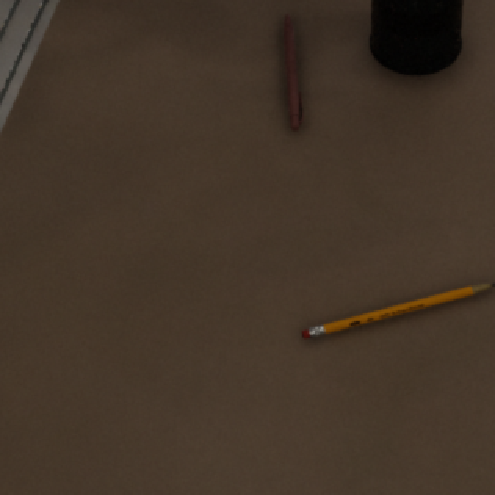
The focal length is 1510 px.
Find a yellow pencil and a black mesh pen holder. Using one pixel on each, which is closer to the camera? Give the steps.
Yellow pencil: at (481, 287), depth: about 116.2 cm
Black mesh pen holder: at (434, 52), depth: about 131.5 cm
Depths: 116.2 < 131.5
Closer: yellow pencil
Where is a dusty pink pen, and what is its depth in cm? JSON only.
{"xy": [293, 94], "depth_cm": 130.7}
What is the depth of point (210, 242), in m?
1.21
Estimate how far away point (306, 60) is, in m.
1.35
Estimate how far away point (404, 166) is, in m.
1.26
